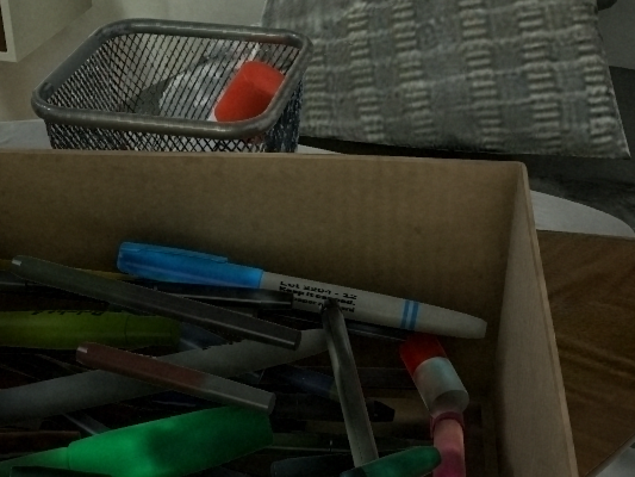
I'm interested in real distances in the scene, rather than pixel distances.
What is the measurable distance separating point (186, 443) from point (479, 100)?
1.120m

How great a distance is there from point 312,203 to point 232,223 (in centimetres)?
3.2

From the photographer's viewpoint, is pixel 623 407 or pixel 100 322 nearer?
pixel 100 322

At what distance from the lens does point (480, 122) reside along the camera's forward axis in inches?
55.26

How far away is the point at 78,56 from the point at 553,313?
0.781 ft

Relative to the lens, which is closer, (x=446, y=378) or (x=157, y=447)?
(x=157, y=447)

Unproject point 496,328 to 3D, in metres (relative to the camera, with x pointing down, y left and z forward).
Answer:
(0.035, -0.069, 0.422)

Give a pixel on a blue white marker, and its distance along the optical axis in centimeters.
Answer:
(408, 318), 39.3 centimeters

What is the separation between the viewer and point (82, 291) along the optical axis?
0.365 meters

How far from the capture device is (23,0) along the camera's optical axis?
6.454 ft

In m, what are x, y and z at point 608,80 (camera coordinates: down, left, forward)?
(-0.200, -0.368, 1.381)

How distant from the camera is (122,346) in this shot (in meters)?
0.383

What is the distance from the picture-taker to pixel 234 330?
1.154 feet

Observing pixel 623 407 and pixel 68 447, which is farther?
pixel 623 407

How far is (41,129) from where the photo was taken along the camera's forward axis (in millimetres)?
1106

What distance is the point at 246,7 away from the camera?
2077 mm

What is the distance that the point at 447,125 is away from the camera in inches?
55.71

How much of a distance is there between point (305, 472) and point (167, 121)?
5.58 inches
